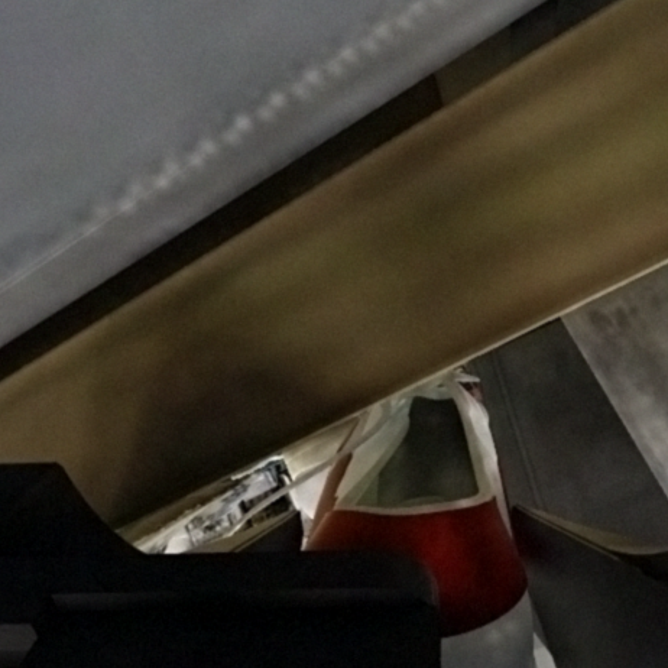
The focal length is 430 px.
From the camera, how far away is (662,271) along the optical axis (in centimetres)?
12.7

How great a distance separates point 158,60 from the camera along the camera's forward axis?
7.6cm

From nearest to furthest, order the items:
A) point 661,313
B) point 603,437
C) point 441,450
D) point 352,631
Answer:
1. point 352,631
2. point 661,313
3. point 441,450
4. point 603,437

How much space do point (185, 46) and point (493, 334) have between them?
7.2 centimetres

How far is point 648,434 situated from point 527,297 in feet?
0.453

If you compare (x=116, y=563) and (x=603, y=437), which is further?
(x=603, y=437)

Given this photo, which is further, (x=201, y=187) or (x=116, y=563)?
(x=201, y=187)

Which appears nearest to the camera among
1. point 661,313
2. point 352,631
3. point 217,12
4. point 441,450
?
point 352,631

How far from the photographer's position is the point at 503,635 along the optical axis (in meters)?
0.087

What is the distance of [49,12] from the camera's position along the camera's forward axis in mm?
87

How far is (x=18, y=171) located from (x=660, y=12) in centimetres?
11.4

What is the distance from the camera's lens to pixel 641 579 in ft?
0.237

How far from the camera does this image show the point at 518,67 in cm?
5.6

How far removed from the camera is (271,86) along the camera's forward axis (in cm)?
6.7

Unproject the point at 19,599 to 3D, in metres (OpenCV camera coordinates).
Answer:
(-0.023, 0.019, 0.039)

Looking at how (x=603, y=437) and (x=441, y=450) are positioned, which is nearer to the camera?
(x=441, y=450)

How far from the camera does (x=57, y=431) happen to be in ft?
0.294

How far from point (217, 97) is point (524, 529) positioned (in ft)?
0.453

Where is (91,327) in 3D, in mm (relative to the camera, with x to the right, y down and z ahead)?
(-44, -3, 87)

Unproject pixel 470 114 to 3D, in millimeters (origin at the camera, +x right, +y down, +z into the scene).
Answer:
(21, -33, 59)

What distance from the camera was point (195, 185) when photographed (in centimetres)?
8.1

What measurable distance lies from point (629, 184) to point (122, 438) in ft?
0.295

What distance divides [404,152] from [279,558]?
0.054 metres
